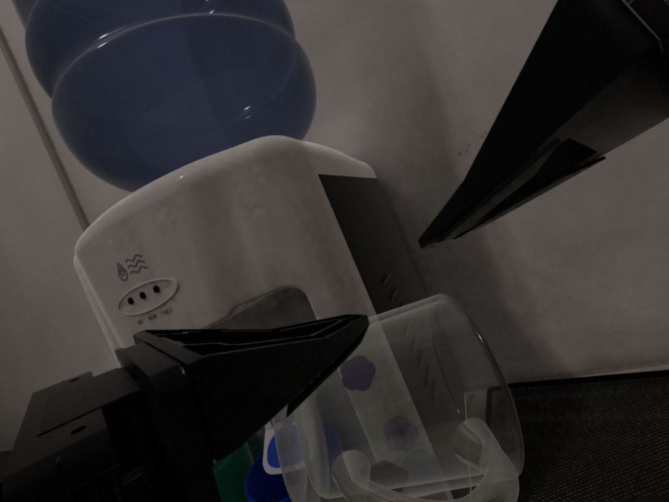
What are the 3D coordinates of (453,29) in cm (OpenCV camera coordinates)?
(14.3, -26.5, 37.1)

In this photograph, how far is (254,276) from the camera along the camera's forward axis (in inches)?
8.24

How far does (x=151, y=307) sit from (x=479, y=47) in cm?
43.7

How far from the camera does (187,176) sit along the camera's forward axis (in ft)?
0.674

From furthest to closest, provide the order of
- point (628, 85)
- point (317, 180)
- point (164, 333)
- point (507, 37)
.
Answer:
point (507, 37) > point (317, 180) > point (164, 333) > point (628, 85)

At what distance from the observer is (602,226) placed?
0.355 meters

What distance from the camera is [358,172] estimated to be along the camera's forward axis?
0.340 metres

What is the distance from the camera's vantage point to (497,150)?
0.262 ft

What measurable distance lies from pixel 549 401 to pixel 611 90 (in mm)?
411

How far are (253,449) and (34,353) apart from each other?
1.037 meters

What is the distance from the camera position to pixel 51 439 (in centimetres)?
5.4

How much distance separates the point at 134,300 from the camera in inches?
9.07

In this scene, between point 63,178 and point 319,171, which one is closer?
point 319,171

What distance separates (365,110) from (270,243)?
303mm

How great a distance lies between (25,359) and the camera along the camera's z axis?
3.152 feet

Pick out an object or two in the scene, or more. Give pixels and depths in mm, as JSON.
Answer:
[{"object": "black mesh tray", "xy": [560, 455], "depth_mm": 290}]

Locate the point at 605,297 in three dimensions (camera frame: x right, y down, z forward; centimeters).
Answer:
(32.2, 5.5, 36.7)

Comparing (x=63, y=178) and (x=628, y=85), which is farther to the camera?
(x=63, y=178)
